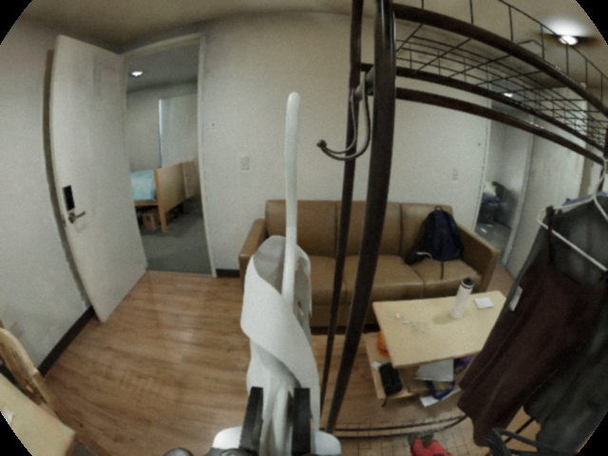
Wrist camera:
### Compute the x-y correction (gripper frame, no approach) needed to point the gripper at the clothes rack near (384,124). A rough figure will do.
8 cm to the right, then 15 cm up

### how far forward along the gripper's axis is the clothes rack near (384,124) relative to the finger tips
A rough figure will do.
~11 cm

